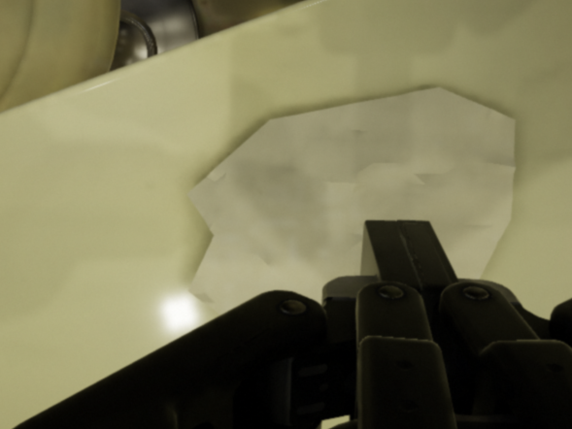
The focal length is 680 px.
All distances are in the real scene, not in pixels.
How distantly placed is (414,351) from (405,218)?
0.354 feet

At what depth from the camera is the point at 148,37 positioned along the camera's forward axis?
3.273 feet

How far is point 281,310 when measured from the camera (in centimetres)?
12.0

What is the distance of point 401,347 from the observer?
3.96 inches

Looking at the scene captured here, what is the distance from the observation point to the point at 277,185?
0.20 metres

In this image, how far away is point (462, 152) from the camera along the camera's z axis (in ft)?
0.68

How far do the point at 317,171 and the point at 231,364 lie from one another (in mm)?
104

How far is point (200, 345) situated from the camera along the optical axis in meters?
0.11

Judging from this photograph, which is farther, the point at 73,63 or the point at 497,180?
the point at 73,63

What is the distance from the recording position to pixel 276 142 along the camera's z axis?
8.05 inches

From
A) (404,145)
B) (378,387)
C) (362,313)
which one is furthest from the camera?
(404,145)

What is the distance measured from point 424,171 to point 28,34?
425mm

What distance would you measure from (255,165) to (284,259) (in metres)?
0.03

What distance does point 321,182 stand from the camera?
20.1 centimetres

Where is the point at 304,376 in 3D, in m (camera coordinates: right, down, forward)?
(0.003, 0.028, 0.119)

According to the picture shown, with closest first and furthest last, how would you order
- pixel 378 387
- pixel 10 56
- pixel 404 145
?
pixel 378 387
pixel 404 145
pixel 10 56

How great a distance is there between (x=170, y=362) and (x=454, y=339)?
0.05 meters

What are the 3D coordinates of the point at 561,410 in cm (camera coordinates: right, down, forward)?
(3.5, 2.5, 8.8)

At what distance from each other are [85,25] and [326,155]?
0.39 metres

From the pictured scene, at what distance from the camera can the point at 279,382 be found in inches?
4.69

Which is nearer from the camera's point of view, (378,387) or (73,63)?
(378,387)

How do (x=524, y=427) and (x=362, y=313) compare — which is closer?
(x=524, y=427)

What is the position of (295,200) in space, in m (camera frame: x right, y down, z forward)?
(0.003, -0.004, 0.203)
